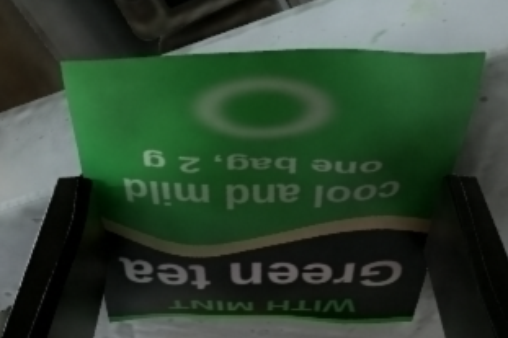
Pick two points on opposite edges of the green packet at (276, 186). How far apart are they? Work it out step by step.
Actual span ≈ 6.2 cm
Opposite edges: (93, 186), (440, 186)
Span in the image = 440 - 93 = 347 px
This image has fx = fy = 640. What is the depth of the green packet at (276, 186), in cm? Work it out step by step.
Depth = focal length · actual span / span in the image = 640 · 6.2 / 347 = 11.4 cm
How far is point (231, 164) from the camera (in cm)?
10.8
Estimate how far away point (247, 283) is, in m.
0.129
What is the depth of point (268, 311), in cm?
13.9
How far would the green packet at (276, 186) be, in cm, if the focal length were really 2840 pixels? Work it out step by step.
Depth = focal length · actual span / span in the image = 2840 · 6.2 / 347 = 50.7 cm
